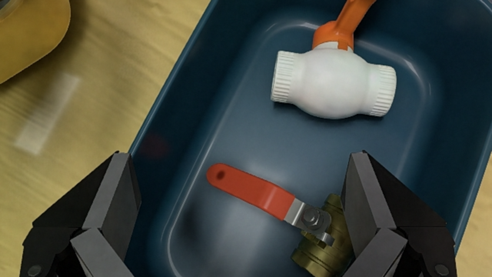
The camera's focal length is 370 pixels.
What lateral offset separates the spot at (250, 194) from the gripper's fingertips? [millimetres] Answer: right 5
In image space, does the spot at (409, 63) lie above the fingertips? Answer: yes
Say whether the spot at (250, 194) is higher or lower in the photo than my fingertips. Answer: lower
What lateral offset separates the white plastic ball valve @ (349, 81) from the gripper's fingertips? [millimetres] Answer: right 62
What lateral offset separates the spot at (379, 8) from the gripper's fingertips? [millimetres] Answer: right 89
